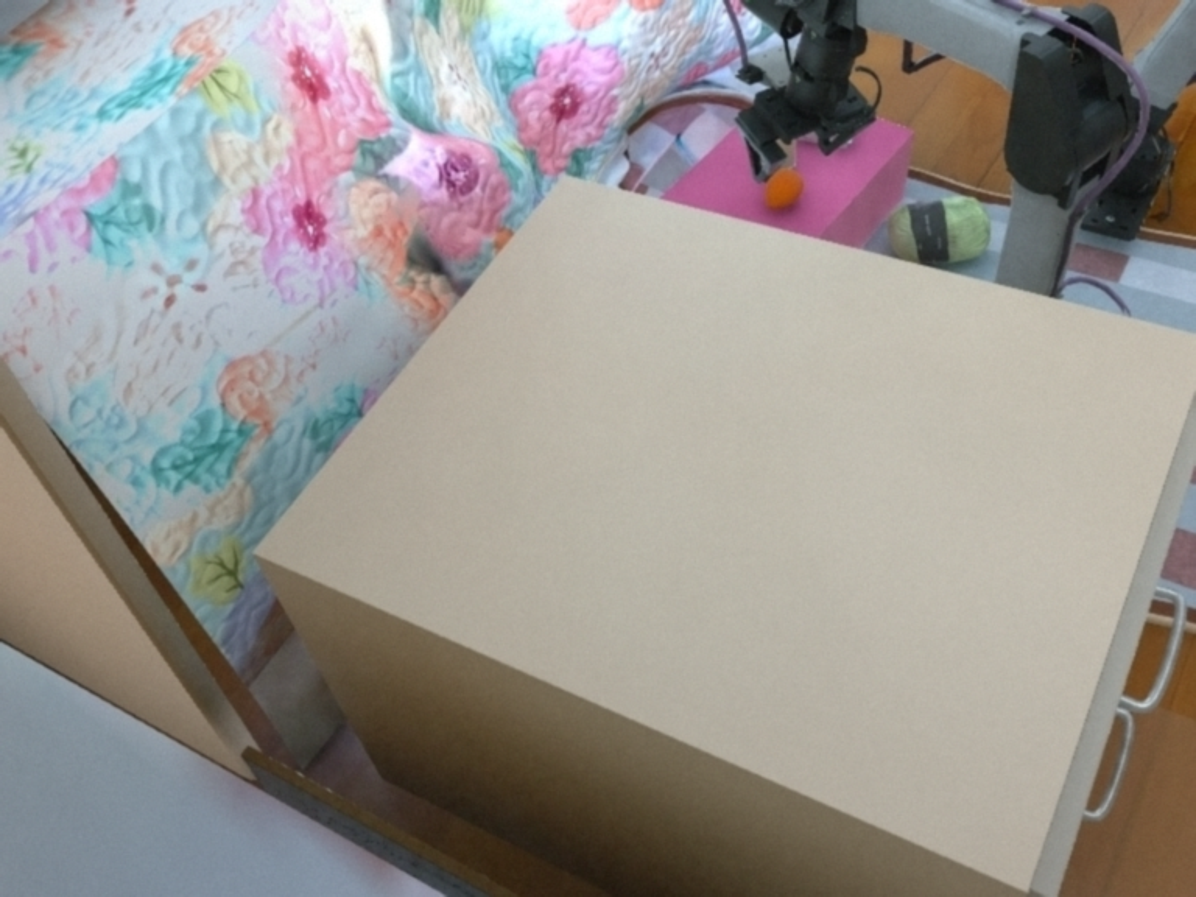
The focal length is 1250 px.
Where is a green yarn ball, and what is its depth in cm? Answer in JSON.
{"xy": [921, 240], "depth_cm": 151.7}
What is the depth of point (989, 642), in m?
0.79
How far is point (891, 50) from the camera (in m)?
1.89
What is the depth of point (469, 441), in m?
0.95
